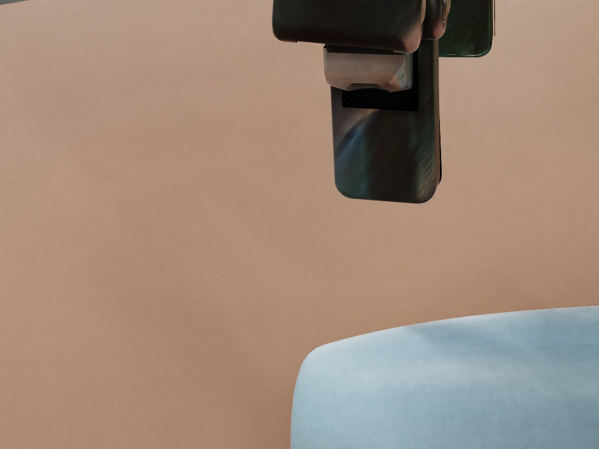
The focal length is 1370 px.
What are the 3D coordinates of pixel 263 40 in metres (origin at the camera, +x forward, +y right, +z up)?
(0.786, -0.021, 0.105)

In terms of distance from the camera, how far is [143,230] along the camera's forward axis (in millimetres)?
586

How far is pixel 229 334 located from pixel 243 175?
0.442 feet

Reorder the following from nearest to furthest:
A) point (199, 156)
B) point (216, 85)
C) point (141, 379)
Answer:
1. point (141, 379)
2. point (199, 156)
3. point (216, 85)

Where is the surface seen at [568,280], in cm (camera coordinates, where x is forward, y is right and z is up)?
(54.3, 10.6, -2.2)

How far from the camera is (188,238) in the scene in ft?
1.899

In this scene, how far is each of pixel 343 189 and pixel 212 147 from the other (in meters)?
0.368

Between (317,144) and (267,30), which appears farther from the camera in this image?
(267,30)

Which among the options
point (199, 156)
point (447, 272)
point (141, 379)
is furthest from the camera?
point (199, 156)

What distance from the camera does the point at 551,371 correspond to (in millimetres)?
362

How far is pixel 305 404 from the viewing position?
38.1 centimetres

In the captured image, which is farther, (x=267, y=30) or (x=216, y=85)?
(x=267, y=30)

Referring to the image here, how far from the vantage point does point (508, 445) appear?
357mm

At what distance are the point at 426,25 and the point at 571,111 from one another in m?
0.436

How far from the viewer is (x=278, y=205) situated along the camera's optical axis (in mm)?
604

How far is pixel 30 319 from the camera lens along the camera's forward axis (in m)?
0.524

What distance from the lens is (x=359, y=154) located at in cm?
29.1

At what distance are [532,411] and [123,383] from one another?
0.177 meters

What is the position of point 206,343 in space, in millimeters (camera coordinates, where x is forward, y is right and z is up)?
(507, -34, -44)

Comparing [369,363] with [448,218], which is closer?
[369,363]

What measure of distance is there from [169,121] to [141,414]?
0.812 ft

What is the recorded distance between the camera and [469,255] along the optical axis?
56.3 cm

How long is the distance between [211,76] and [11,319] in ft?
0.826
